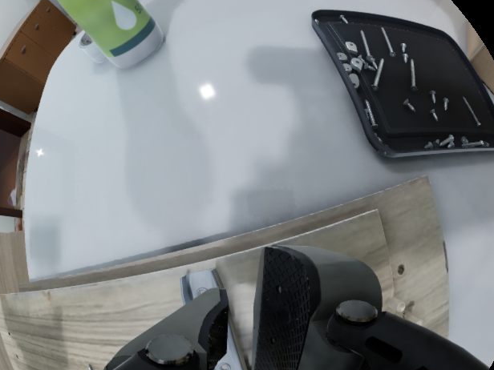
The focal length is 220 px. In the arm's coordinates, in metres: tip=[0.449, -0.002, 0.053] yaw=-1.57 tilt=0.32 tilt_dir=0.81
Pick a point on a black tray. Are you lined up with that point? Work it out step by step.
Black tray: at (394, 84)
Spot straight below the gripper: (245, 286)
Gap right in the picture: about 0.132 m
Gap up in the picture: about 0.144 m
Picture right, in the arm's axes = (cos(yaw), sin(yaw)) = (cos(-1.57), sin(-1.57)) = (0.001, -1.000)
Picture up, in the arm's axes = (-sin(yaw), cos(yaw)) = (1.000, 0.001)
Move = gap right * picture right + gap up * picture up = 0.132 * (0.001, -1.000) + 0.144 * (1.000, 0.001) = (0.144, -0.132) m
Target = tip + move = (0.449, -0.002) + (0.144, -0.132) = (0.593, -0.134) m
Length of the move = sqrt(0.144^2 + (-0.132)^2) = 0.195 m
Lined up (within 0.02 m)? 0.195 >= 0.02, so no
